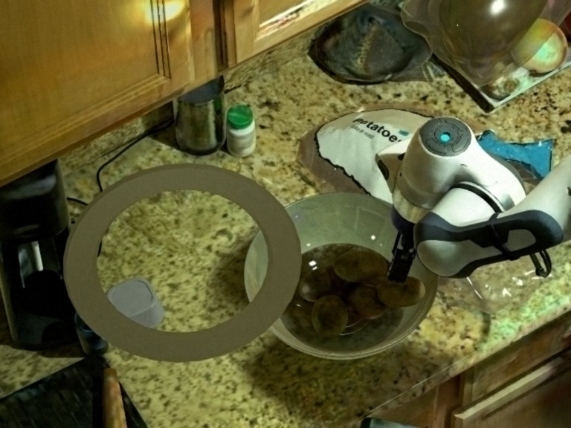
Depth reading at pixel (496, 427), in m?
3.8
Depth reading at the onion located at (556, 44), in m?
3.7
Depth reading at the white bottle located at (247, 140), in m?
3.7
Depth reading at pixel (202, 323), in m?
3.5
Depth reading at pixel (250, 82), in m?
3.8
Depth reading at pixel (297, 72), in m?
3.8
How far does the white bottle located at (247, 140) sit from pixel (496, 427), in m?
0.6
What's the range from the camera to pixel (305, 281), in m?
3.5
